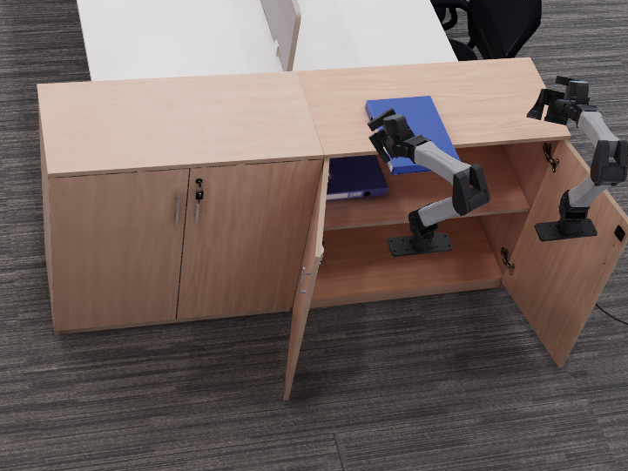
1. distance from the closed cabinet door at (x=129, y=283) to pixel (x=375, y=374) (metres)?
approximately 0.99 m
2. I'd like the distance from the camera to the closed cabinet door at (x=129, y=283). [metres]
approximately 4.21 m
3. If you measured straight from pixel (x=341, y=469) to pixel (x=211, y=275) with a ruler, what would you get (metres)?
approximately 0.83 m
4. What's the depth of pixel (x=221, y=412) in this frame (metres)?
approximately 4.26 m
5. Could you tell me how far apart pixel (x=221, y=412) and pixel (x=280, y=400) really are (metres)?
approximately 0.22 m
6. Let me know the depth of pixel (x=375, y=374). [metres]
approximately 4.46 m
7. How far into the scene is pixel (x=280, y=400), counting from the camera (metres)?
approximately 4.33 m
